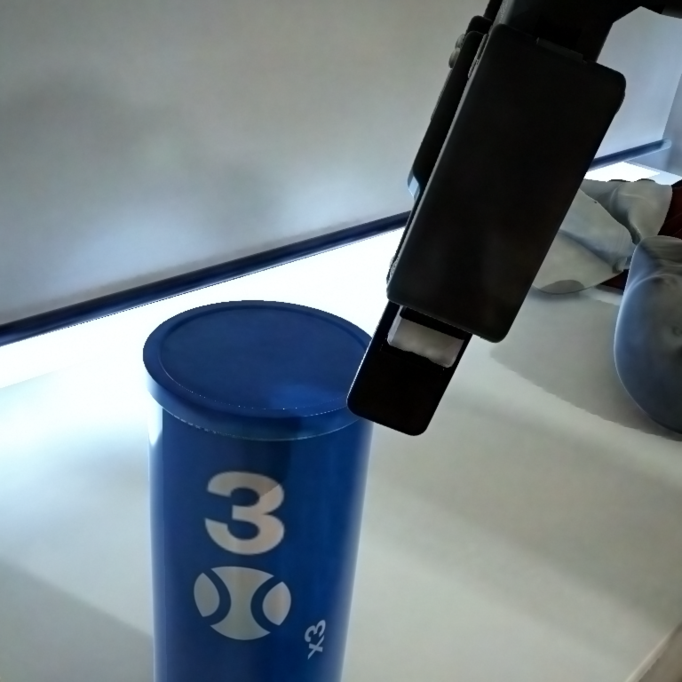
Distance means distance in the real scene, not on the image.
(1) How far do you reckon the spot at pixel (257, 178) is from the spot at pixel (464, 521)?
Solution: 337 mm
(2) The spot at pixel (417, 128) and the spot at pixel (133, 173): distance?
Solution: 321 mm
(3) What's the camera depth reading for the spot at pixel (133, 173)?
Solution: 639 mm
